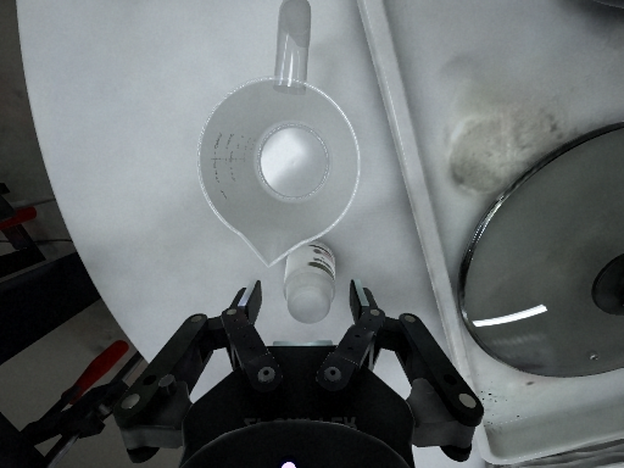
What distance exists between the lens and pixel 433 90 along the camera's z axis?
17.9cm

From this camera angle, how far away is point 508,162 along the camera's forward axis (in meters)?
0.195

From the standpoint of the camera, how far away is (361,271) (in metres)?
0.232

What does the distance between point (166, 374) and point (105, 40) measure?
231 mm

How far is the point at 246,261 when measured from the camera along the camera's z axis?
9.06 inches

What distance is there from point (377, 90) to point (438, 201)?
102 millimetres

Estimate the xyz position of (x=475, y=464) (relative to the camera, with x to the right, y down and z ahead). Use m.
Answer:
(0.217, 0.305, 0.320)

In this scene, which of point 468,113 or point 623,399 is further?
point 623,399

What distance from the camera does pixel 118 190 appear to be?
0.210m

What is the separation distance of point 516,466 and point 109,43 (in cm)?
59.1

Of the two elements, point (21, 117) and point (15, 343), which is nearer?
point (15, 343)

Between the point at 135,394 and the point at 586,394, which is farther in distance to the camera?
the point at 586,394

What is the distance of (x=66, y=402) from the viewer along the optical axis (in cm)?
27.4

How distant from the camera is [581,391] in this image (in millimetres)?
271

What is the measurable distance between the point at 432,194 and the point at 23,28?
330 millimetres

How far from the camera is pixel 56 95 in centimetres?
18.7

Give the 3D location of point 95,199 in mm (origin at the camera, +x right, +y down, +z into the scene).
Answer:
(-190, -31, 213)
